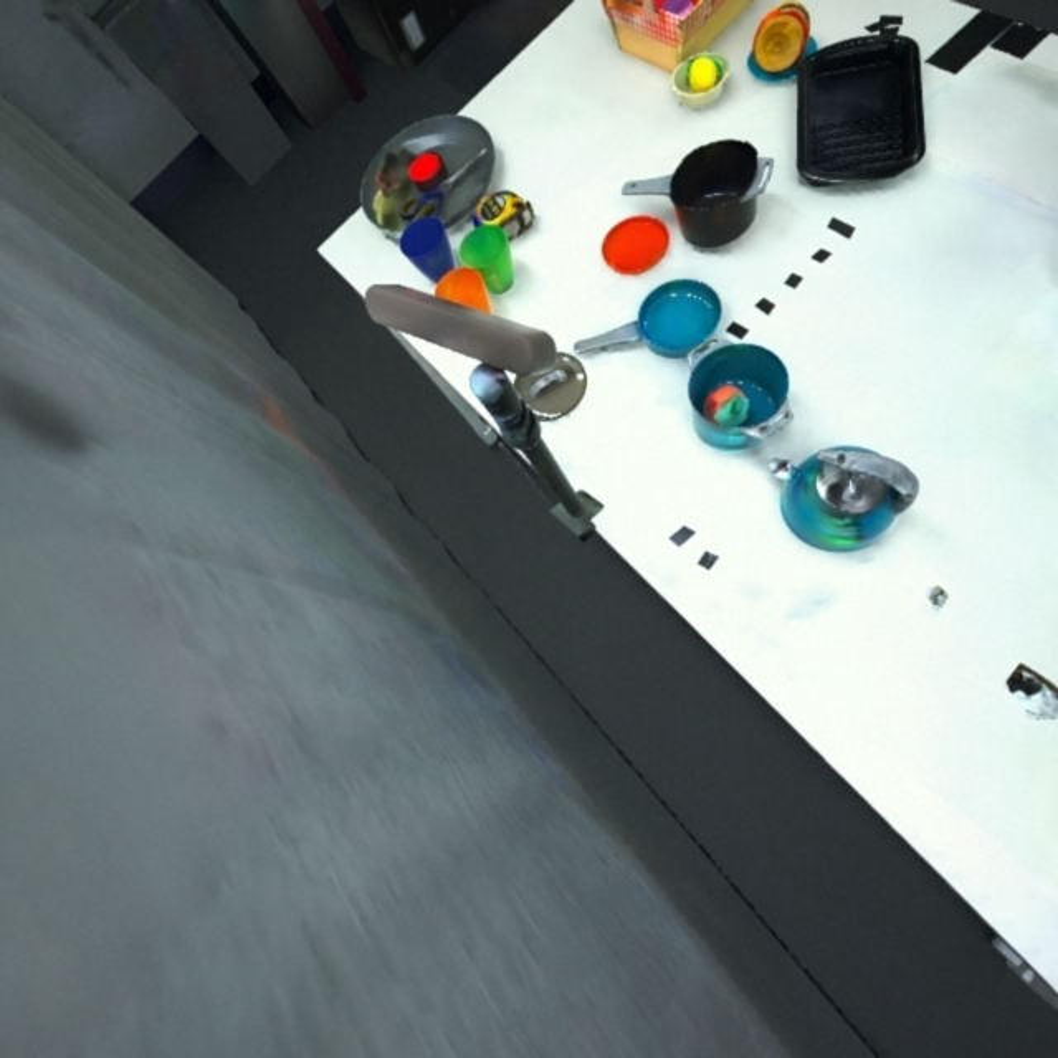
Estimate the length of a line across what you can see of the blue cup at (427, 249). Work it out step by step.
Actual size ≈ 7.0 cm
Edges: (411, 263), (446, 234)
Apparent size = √((446 - 411)² + (263 - 234)²) = 45 px
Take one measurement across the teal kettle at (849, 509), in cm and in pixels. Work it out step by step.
Actual size ≈ 12.0 cm
Edges: (837, 446), (858, 550)
Apparent size = √((858 - 837)² + (550 - 446)²) = 106 px
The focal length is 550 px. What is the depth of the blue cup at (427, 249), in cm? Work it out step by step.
Depth = focal length · actual size / apparent size = 550 · 7.0 / 45 = 85.6 cm
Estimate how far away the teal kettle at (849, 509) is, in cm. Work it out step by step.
Depth = focal length · actual size / apparent size = 550 · 12.0 / 106 = 62.3 cm
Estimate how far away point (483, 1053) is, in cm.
32.5
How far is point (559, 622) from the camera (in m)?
1.496
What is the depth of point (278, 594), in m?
0.555
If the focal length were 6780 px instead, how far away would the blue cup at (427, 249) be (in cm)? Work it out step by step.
Depth = focal length · actual size / apparent size = 6780 · 7.0 / 45 = 1054.7 cm
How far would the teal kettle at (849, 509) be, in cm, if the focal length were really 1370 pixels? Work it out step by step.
Depth = focal length · actual size / apparent size = 1370 · 12.0 / 106 = 155.1 cm
